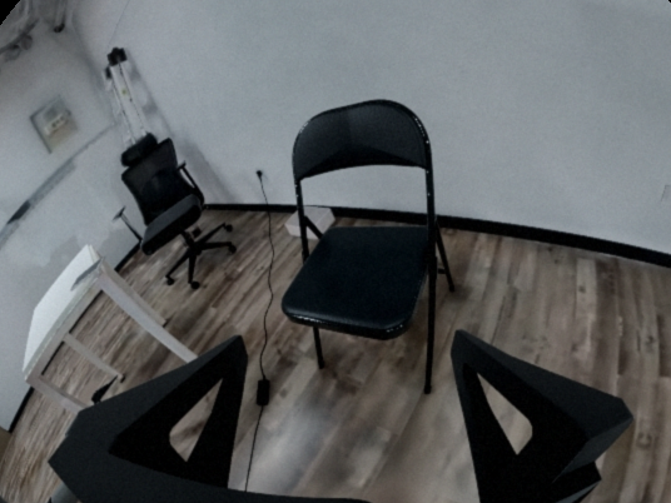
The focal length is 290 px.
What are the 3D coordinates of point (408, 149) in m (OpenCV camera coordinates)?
(0.187, -0.266, 0.706)

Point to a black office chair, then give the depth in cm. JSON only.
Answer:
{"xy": [188, 210], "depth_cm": 168.2}

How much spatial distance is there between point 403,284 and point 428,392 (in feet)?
1.383

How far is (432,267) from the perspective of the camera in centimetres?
75.3

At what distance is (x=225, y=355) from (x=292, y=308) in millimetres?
714

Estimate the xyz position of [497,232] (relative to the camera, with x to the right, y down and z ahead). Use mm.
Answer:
(771, -102, 1236)

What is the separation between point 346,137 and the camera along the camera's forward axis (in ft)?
2.620

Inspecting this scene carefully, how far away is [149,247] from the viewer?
5.228 ft

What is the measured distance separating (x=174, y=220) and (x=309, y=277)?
1.261 meters

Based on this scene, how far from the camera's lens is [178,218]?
5.435 ft

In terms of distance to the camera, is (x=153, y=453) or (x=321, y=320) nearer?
(x=153, y=453)

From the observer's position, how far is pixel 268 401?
1.038 m

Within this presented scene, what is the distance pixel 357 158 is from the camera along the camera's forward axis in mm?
813

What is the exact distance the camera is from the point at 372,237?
0.911m

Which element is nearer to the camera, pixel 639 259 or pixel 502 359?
pixel 502 359

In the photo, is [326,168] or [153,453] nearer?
[153,453]

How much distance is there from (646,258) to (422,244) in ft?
3.723

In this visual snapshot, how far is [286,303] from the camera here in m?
0.819
